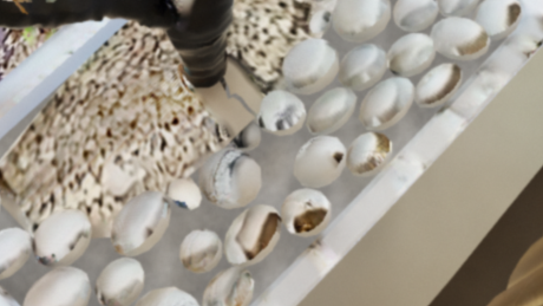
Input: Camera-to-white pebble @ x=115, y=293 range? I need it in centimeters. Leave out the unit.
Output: 31.3
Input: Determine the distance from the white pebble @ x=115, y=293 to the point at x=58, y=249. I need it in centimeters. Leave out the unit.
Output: 2.6
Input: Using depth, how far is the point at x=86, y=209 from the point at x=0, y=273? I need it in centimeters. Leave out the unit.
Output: 3.8
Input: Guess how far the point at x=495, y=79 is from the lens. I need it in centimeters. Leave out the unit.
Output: 34.3
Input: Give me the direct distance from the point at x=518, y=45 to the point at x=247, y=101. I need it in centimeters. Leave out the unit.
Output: 11.4
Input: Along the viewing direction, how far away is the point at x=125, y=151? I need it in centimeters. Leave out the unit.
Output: 33.6
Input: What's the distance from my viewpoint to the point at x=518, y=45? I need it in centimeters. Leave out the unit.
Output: 34.7
